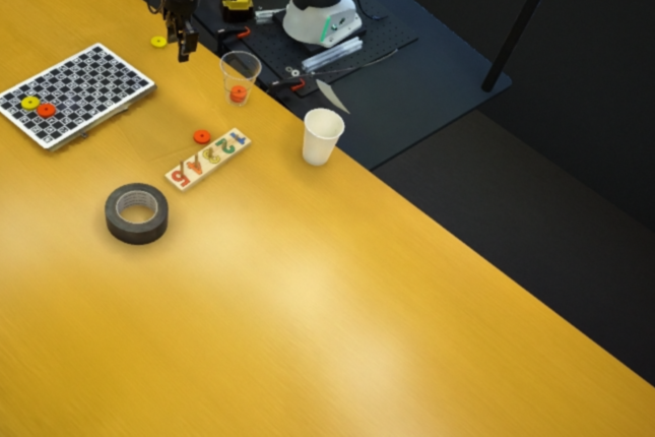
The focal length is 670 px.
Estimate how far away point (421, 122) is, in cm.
173.5
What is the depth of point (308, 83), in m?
1.735
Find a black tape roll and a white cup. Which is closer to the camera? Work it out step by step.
Black tape roll: pixel (143, 231), depth ≈ 127.7 cm
White cup: pixel (317, 141), depth ≈ 144.3 cm
Compare the depths: 127.7 < 144.3
Closer: black tape roll
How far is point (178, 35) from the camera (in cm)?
136.1
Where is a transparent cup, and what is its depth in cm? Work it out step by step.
Location: (240, 82)
Edges: (225, 98), (247, 52)
Span in the image = √((247 − 225)² + (98 − 52)²) = 51 px
Real span ≈ 12.0 cm
Depth = focal length × real span ÷ span in the image = 670 × 12.0 ÷ 51 = 157.6 cm
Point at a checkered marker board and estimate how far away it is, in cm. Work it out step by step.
Location: (90, 88)
Edges: (18, 126), (131, 66)
Span in the image = √((131 − 18)² + (126 − 66)²) = 128 px
Real span ≈ 29.6 cm
Depth = focal length × real span ÷ span in the image = 670 × 29.6 ÷ 128 = 154.9 cm
